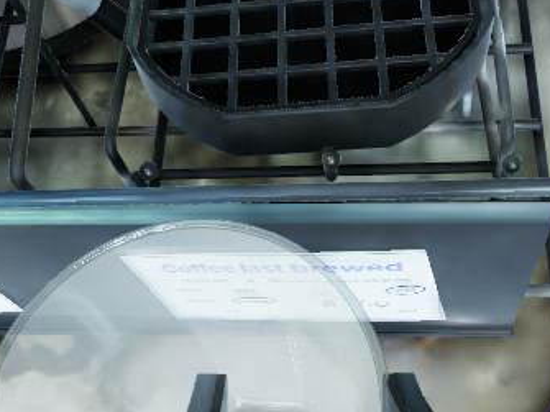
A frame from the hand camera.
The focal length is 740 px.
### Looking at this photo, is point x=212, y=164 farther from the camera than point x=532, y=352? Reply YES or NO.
YES

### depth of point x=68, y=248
~23 centimetres

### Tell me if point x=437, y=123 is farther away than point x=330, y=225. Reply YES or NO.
YES

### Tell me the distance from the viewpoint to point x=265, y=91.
~23 centimetres

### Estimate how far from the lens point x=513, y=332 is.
~27 centimetres

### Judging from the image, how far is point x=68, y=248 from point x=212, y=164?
~11 centimetres

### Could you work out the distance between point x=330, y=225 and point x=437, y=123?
~13 centimetres

